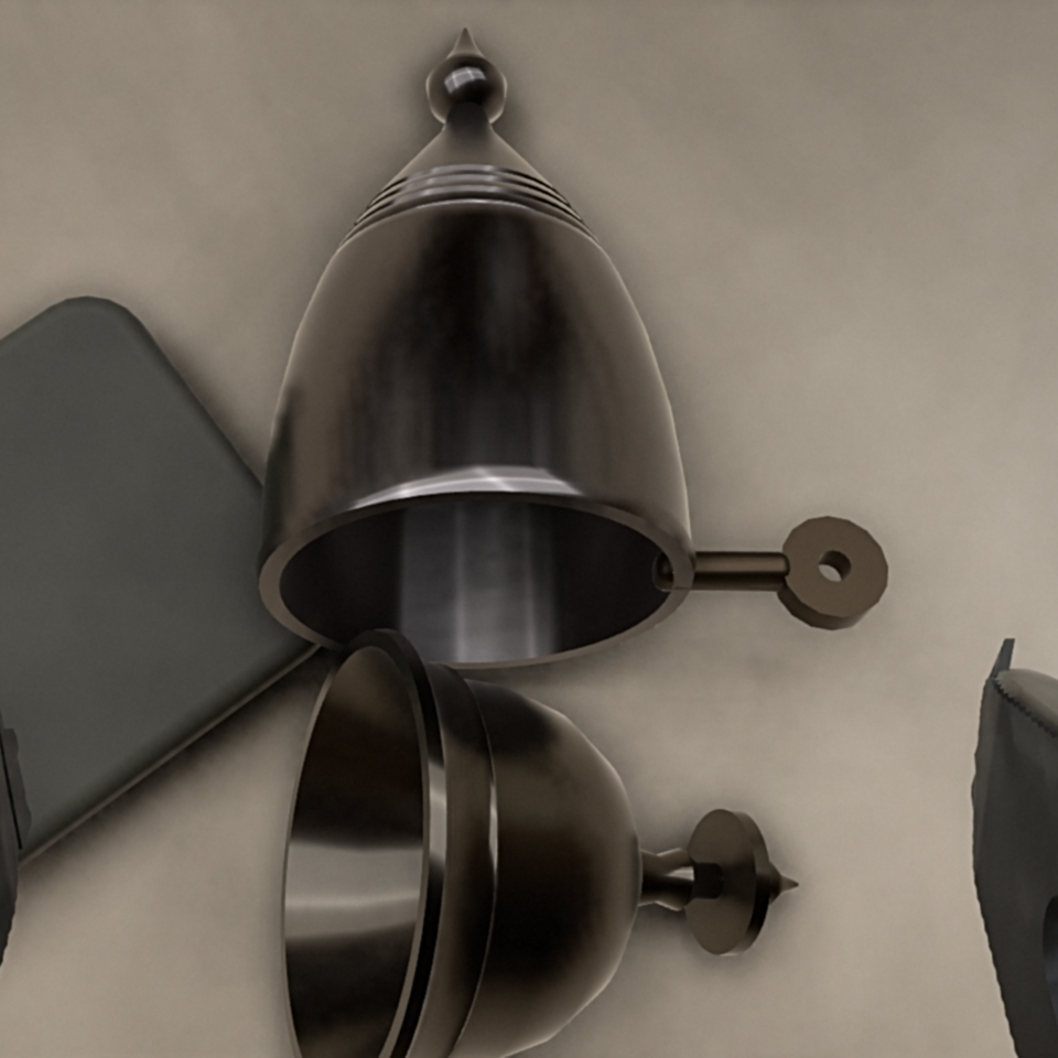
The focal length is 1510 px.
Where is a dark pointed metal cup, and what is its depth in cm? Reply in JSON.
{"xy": [549, 419], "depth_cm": 15.5}
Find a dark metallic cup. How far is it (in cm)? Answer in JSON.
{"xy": [452, 860], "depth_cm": 15.1}
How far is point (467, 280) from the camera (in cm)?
16.3
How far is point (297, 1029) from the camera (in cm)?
18.0
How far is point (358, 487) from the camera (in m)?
0.151
